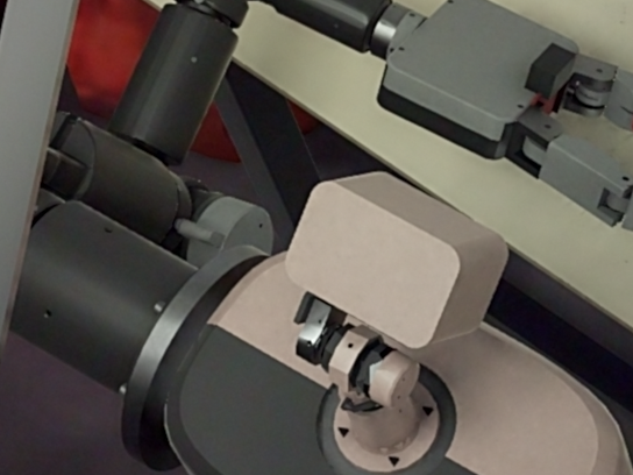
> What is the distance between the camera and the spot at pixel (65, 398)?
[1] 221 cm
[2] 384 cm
2
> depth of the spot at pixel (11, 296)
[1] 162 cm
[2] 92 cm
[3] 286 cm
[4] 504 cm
1
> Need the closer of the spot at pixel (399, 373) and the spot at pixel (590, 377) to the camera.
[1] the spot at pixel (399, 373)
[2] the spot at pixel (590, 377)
1
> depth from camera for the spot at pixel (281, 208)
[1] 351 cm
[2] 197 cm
1
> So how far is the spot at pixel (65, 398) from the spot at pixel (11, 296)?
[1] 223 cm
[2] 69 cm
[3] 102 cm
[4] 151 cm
1
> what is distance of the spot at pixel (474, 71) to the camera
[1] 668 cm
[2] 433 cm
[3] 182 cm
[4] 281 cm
4
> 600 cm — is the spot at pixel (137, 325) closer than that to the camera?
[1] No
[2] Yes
2
